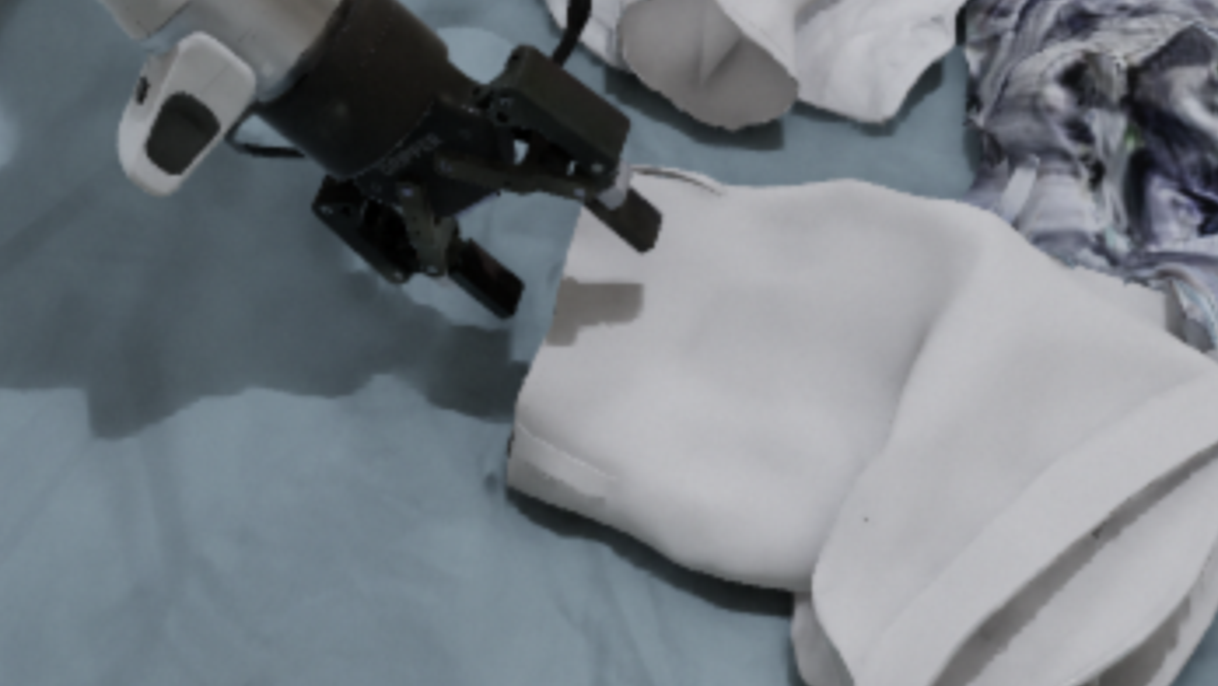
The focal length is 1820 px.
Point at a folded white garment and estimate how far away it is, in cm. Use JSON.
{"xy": [1027, 544], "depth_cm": 71.5}
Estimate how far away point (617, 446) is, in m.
0.777
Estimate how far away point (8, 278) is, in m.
0.875
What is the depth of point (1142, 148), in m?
0.876
